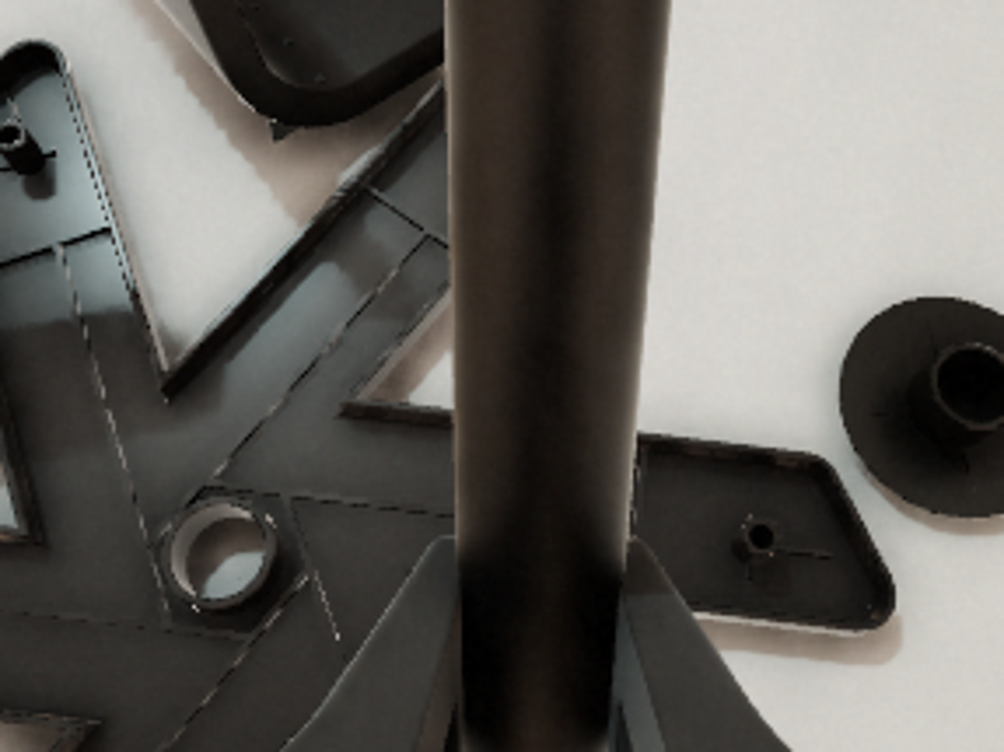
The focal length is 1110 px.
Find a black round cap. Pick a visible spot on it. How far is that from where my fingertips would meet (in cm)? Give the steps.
Where the fingertips would meet: pixel (538, 584), depth ≈ 11.1 cm
Black round cap: pixel (932, 417), depth ≈ 23.4 cm
Forward = object depth - fingertip depth = 23.4 - 11.1 = 12.3 cm
Right of the fingertips ≈ 8.1 cm
Down from the fingertips ≈ -0.3 cm
Straight-line distance = √(forward² + right² + down²) = √(12.3² + 8.1² + (-0.3)²) = 14.7 cm
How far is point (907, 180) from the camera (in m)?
0.270
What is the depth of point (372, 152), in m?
0.266
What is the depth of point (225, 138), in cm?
26.6
